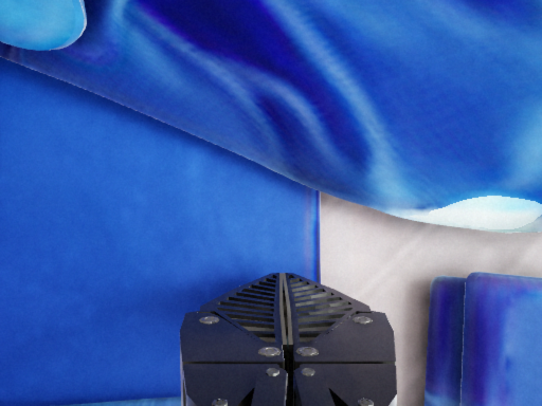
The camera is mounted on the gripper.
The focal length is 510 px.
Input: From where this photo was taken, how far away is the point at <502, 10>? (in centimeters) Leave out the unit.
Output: 19.5
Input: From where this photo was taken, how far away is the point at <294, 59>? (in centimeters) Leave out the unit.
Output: 18.8
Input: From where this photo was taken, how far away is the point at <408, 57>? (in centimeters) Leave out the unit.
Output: 18.8
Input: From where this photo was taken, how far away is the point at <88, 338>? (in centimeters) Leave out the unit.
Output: 19.3
